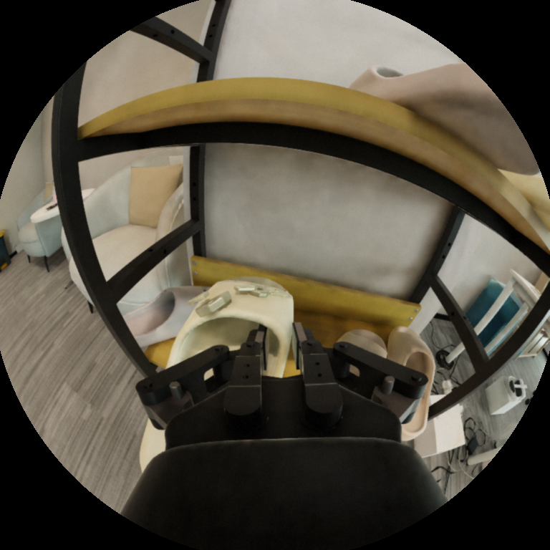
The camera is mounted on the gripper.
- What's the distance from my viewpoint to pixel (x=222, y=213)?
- 41.7 centimeters.
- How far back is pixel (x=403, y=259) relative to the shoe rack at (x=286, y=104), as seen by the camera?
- 30.6 centimeters.
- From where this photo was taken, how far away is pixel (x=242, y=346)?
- 10.8 centimeters.
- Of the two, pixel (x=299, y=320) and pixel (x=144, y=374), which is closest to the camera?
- Pixel (x=144, y=374).
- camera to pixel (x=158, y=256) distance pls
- 28.4 centimeters.
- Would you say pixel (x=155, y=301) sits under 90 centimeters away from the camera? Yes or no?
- Yes.
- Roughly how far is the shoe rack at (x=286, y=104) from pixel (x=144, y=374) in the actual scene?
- 42.5 centimeters.
